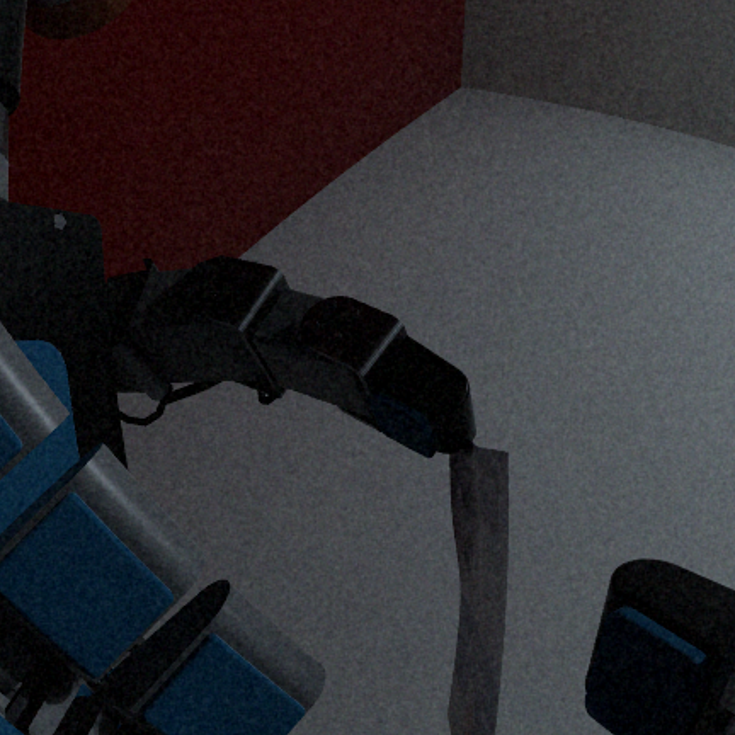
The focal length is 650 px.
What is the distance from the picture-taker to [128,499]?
0.09 m

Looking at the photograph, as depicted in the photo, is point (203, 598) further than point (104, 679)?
No

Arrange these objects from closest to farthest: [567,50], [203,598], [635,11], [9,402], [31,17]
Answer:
1. [9,402]
2. [203,598]
3. [31,17]
4. [635,11]
5. [567,50]

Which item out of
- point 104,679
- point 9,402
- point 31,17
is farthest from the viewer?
point 31,17

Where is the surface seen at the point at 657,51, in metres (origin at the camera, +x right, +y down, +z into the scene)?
(0.684, -0.784, 1.360)

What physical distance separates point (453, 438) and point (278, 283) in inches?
2.74

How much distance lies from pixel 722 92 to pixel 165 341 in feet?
5.25

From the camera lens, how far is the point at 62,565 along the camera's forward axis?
8.2 cm

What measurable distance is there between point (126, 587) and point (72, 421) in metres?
0.10

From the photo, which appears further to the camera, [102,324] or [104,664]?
[102,324]

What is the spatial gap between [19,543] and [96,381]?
11.6 centimetres

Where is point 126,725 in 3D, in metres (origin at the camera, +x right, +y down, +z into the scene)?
(-0.045, 0.063, 0.101)

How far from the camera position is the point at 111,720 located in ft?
0.30

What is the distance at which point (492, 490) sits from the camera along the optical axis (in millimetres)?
124

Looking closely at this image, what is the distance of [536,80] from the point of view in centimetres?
157.2

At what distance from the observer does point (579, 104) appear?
5.102ft

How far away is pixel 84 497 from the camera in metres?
0.09

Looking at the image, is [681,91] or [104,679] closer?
[104,679]

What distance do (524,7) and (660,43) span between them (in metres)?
0.35

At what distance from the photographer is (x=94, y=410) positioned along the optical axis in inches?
7.35

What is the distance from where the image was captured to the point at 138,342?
0.677 ft

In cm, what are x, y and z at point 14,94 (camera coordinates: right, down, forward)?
(-10.5, -8.2, 16.4)
